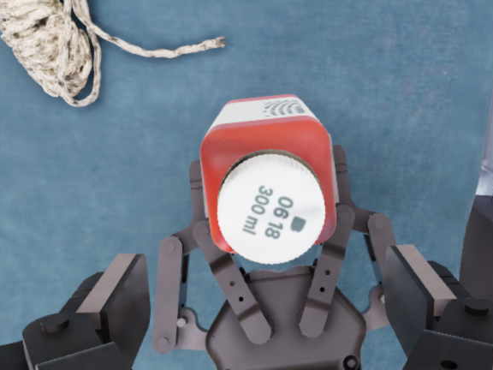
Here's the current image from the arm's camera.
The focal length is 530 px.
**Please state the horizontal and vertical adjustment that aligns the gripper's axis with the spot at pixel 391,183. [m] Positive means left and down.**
[-0.104, +0.041]

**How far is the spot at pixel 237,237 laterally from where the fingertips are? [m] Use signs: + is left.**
+0.011

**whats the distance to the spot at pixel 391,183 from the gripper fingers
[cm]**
29.6

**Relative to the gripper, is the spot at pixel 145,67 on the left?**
yes

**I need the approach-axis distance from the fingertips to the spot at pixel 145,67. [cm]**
27.3

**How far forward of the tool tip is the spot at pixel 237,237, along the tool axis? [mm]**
48

